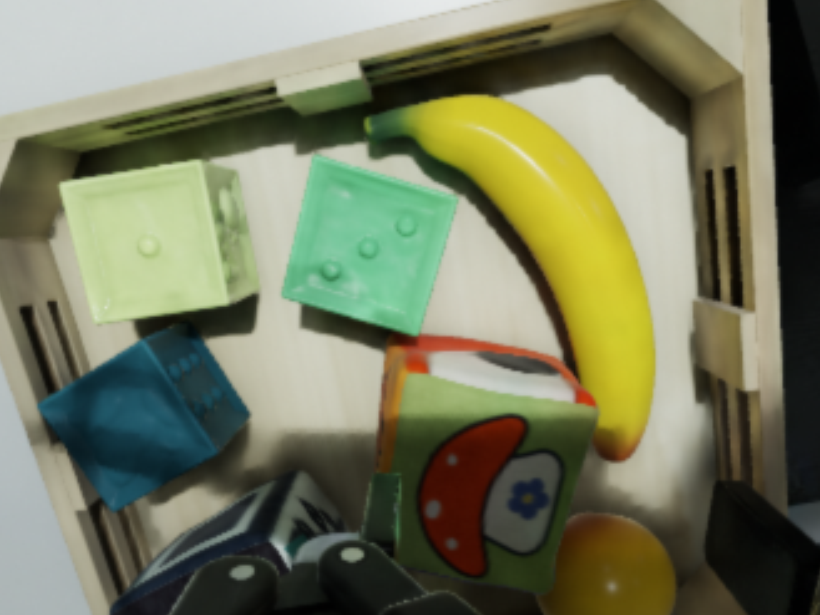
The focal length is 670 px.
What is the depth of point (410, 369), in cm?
23.2
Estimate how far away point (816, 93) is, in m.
0.839
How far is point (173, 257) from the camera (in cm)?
25.2
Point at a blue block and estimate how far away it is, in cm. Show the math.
Location: (170, 407)
Endpoints: (75, 461), (221, 370)
Apparent span = sqrt((221 - 75)^2 + (461 - 370)^2) = 172 px
Actual span: about 7.4 cm
Distance = focal length * actual span / apparent span = 670 * 7.4 / 172 = 28.8 cm
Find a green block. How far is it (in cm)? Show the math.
Location: (357, 272)
Endpoints: (296, 225), (438, 266)
Apparent span = sqrt((438 - 296)^2 + (266 - 225)^2) = 148 px
Actual span: about 5.4 cm
Distance = focal length * actual span / apparent span = 670 * 5.4 / 148 = 24.4 cm
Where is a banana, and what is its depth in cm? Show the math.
Location: (599, 275)
Endpoints: (440, 99), (652, 391)
Apparent span = sqrt((652 - 440)^2 + (391 - 99)^2) = 361 px
Actual span: about 14.6 cm
Distance = focal length * actual span / apparent span = 670 * 14.6 / 361 = 27.1 cm
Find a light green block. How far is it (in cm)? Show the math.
Location: (163, 267)
Endpoints: (77, 254), (249, 226)
Apparent span = sqrt((249 - 77)^2 + (254 - 226)^2) = 174 px
Actual span: about 7.2 cm
Distance = focal length * actual span / apparent span = 670 * 7.2 / 174 = 27.7 cm
